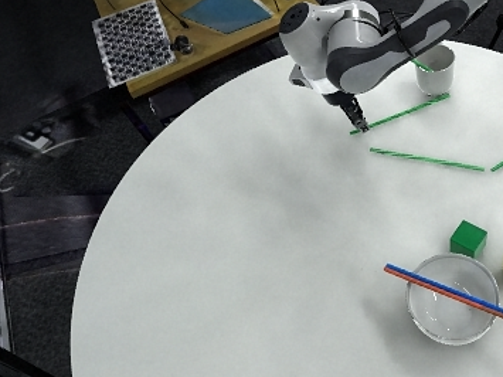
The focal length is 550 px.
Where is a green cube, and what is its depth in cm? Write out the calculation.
Pixel: (472, 240)
Edge pixels: (453, 234), (483, 249)
Size in pixels = √((483 - 453)² + (249 - 234)²) = 34 px
Physical size ≈ 6.1 cm
Depth = focal length × physical size / size in pixels = 550 × 6.1 / 34 = 98.7 cm
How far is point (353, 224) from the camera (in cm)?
112.2
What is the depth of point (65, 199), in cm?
229.9
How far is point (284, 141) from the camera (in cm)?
129.3
